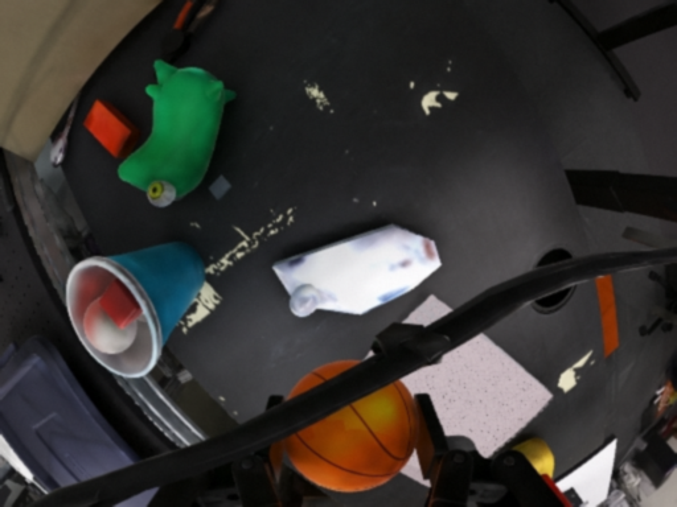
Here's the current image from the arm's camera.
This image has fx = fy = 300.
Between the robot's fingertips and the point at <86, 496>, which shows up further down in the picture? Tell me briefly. In the picture, the point at <86, 496> appears further down.
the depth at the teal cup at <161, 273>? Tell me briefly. Roughly 19.8 centimeters from the viewpoint.
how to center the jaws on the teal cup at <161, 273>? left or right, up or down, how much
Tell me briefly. 14.0 centimeters to the left and 4.1 centimeters up, roughly.
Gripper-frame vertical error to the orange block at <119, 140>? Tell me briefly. A correction of 16.0 centimeters up.
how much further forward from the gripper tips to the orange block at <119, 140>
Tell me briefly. Approx. 14.0 centimeters.
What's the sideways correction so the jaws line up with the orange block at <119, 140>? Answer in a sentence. My estimate is 22.8 centimeters to the left.
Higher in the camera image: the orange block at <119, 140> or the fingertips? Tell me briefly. In the camera image, the orange block at <119, 140> appears higher than the fingertips.
